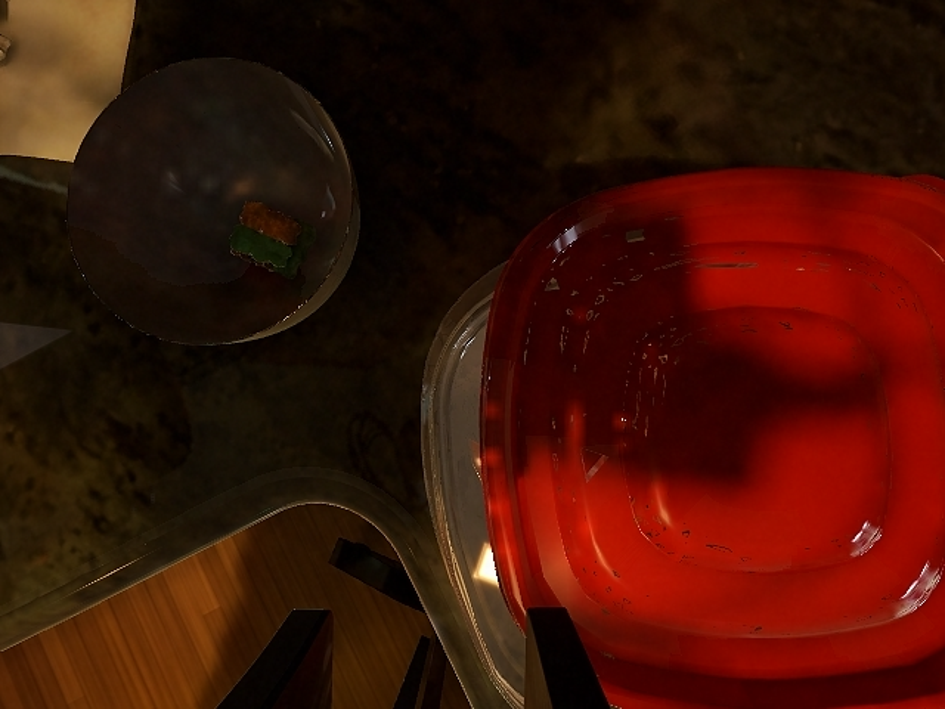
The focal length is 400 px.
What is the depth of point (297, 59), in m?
0.230
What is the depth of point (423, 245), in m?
0.221
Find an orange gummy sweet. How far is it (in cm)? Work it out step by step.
Location: (290, 229)
Opposite edges: (243, 210), (298, 234)
Size in the image = √((298 - 243)² + (234 - 210)²) = 60 px
True size ≈ 2.9 cm
Distance from the camera = focal length · true size / size in the image = 400 · 2.9 / 60 = 19.3 cm
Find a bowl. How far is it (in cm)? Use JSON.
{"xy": [225, 139], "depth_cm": 20.1}
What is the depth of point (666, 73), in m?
0.222
